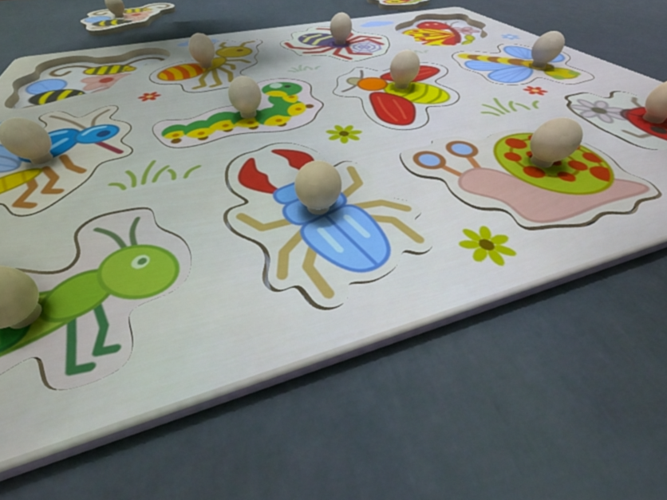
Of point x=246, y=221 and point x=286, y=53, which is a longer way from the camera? point x=286, y=53
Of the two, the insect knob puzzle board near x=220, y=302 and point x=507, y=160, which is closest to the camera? the insect knob puzzle board near x=220, y=302
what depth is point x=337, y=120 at 11.9 cm
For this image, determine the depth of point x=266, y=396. 5.8 cm
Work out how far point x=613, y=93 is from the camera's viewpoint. 13.9 cm
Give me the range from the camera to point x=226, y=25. 22.9 cm
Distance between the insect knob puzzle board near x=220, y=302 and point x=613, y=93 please 18.0 cm
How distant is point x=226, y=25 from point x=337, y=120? 18.3 cm
